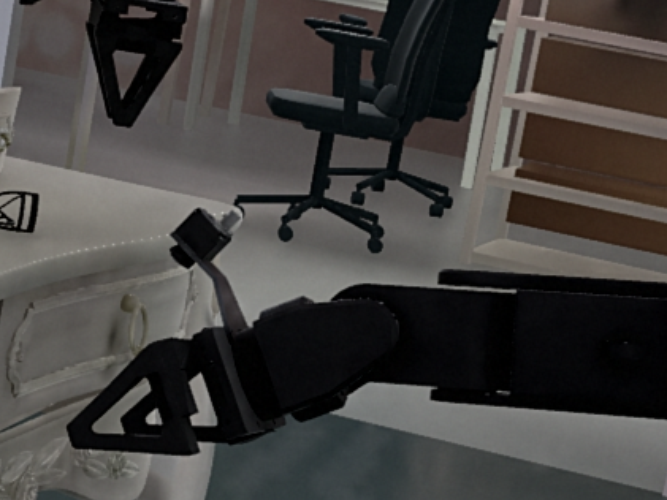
I'm wondering how far the surface at (376, 307) is from the surface at (178, 416). Answer in a sentence.
=> Between the surface at (178, 416) and the surface at (376, 307), the distance is 12.9 centimeters.
I'm wondering how far the surface at (138, 269) is from the surface at (221, 402). Answer in a sentence.
=> Between the surface at (221, 402) and the surface at (138, 269), the distance is 42.0 centimeters.
I'm wondering how far the surface at (13, 404) is from the surface at (580, 407). Answer in a sentence.
=> Between the surface at (580, 407) and the surface at (13, 404), the distance is 54.6 centimeters.
Given the surface at (525, 385) and the surface at (13, 404), return the one closer to the camera. Answer in a sentence.
=> Checking the surface at (525, 385) against the surface at (13, 404), the one with less depth is the surface at (525, 385).
Distance of the surface at (138, 269) from the lens? Answer in a sentence.
=> Relative to the camera, the surface at (138, 269) sits at a depth of 161.9 centimeters.
What depth would a depth sensor at the camera report for the surface at (221, 402)? Answer in a sentence.
=> The surface at (221, 402) lies at roughly 121.7 centimeters from the camera.
How much distance separates the camera from the surface at (178, 416)? Answer in a sentence.
=> Seen from the camera, the surface at (178, 416) lies at a depth of 109.2 centimeters.
From this vantage point, how far off is the surface at (580, 407)? Answer in a sentence.
=> The range from the camera to the surface at (580, 407) is 109.5 centimeters.
